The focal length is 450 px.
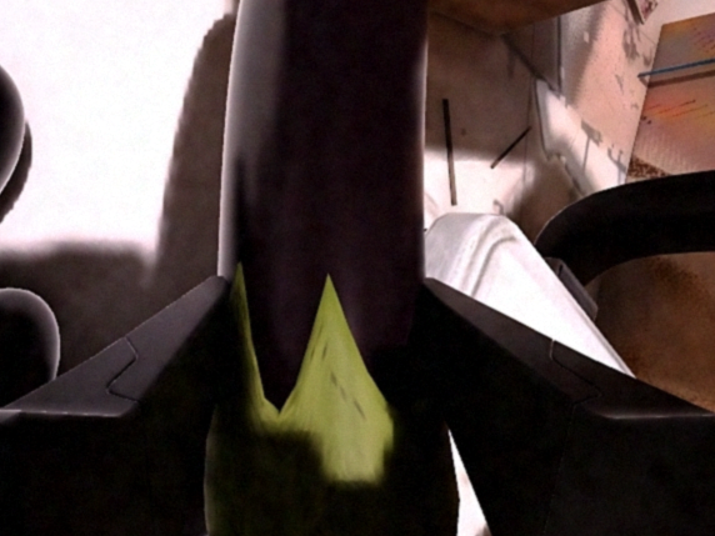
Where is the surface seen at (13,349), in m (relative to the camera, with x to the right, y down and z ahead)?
(-0.113, 0.025, 0.139)

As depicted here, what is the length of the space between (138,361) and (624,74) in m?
0.623

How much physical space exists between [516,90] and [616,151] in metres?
0.200

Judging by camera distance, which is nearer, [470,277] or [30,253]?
[30,253]

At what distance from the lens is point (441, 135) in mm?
335

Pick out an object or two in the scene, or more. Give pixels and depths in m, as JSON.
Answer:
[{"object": "purple eggplant", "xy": [308, 505], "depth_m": 0.082}]

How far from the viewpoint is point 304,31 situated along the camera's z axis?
0.332ft

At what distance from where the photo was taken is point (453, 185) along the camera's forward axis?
0.345 m

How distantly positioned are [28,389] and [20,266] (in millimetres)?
55

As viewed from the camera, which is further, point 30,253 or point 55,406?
point 30,253

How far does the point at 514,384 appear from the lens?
76 mm

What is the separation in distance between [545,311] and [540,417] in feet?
0.657

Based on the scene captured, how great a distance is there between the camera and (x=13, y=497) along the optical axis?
3.4 cm

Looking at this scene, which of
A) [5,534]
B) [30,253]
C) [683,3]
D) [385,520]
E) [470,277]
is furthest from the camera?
[683,3]

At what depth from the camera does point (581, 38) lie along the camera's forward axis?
46.5 cm

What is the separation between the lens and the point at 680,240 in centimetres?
34.1

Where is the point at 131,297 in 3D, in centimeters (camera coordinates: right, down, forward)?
(-10.5, 1.1, 20.1)

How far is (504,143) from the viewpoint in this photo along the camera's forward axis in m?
0.389
